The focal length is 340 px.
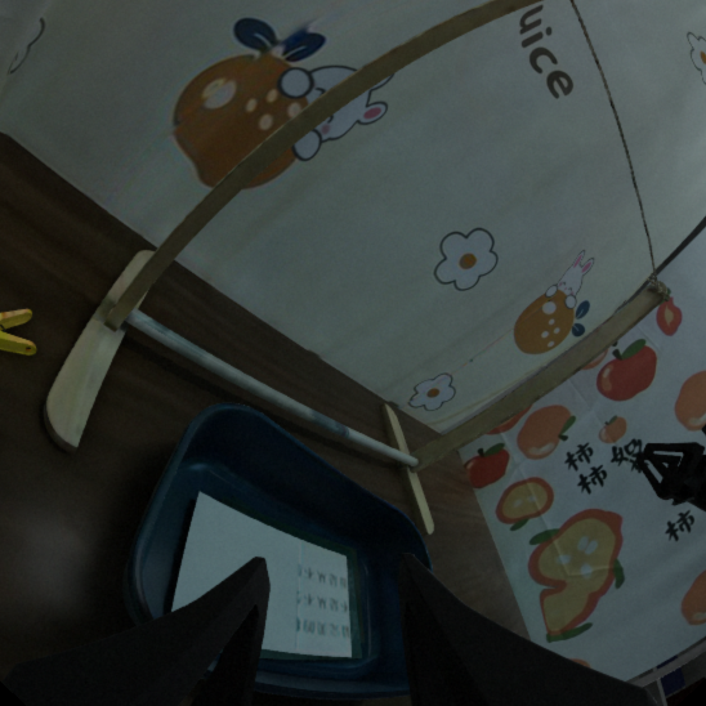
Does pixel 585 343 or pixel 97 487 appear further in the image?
pixel 585 343

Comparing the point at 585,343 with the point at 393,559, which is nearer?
the point at 393,559

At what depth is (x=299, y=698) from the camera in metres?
0.15

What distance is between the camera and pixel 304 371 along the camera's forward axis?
17.21 inches

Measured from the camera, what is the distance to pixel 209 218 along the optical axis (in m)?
0.18

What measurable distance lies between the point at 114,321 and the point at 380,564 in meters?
0.31

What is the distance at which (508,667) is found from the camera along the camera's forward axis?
0.03m

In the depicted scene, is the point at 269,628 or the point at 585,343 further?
the point at 585,343

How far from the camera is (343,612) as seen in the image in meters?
0.22

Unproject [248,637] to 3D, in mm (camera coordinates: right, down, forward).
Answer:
(-27, 75, 64)

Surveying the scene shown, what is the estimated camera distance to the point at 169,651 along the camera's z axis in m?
0.03

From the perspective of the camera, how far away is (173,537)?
170mm

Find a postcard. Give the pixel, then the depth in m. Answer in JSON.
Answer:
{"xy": [354, 634], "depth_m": 0.210}

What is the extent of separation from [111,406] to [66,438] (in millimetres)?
52

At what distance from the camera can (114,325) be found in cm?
20.6

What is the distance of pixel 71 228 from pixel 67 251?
0.03 meters

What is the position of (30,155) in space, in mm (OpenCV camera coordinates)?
(-340, -200, 196)

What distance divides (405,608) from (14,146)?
47.0cm

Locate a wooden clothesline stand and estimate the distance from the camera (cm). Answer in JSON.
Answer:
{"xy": [86, 378], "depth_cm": 17.1}
